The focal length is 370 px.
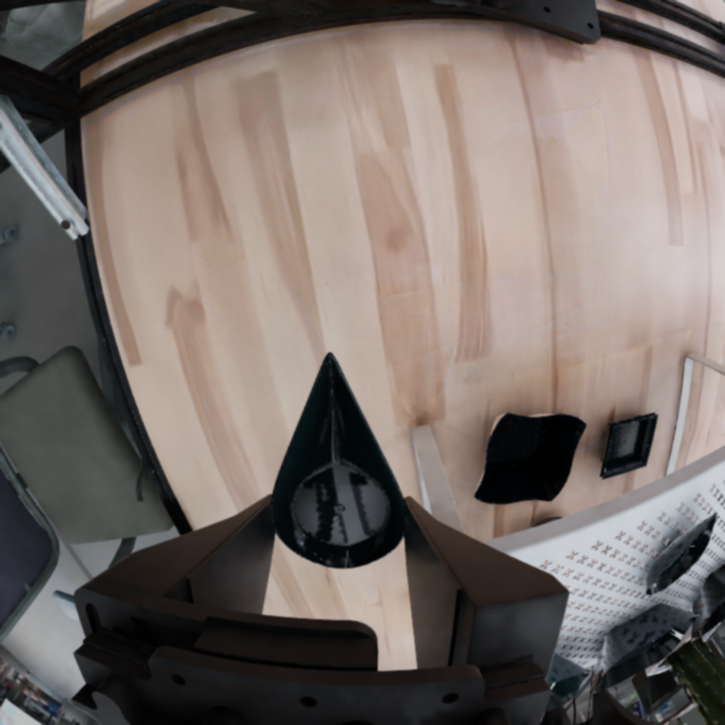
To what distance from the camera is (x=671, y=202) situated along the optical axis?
0.237m

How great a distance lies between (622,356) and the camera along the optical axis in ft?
0.931

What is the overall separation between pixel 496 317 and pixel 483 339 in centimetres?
2.0

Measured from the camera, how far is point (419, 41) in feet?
0.670

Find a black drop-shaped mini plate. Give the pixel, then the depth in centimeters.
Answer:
[337, 520], 13.9 centimeters

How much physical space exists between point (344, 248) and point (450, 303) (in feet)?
0.291

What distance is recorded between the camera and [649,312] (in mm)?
271

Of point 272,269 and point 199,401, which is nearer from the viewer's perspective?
point 272,269

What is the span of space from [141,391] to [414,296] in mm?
250

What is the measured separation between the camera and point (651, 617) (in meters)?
0.176

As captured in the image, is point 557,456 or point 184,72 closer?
point 184,72

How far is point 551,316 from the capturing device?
27.3 cm

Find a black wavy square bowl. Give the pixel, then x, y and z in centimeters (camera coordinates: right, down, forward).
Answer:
(534,456), at (16.0, 8.7, 31.2)

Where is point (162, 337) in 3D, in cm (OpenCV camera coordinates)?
(-16.6, -2.1, 27.6)

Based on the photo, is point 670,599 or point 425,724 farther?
point 670,599

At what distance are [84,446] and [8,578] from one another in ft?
1.614

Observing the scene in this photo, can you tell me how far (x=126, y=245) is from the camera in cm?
25.2

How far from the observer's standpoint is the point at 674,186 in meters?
0.232

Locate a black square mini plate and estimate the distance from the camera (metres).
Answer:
[629,440], 0.303 metres

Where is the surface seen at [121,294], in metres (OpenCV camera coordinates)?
(-0.204, -0.058, 0.264)
